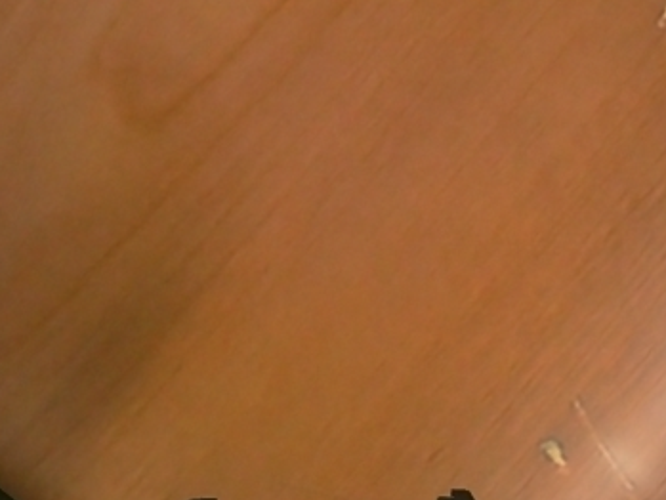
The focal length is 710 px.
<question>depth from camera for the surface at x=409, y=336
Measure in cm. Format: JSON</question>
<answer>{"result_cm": 18}</answer>
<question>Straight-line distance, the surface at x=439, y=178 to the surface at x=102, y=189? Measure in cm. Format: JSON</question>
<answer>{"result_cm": 8}</answer>
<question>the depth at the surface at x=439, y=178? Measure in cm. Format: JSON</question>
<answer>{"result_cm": 17}</answer>
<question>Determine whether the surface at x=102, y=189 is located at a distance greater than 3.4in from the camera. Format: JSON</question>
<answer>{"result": true}</answer>
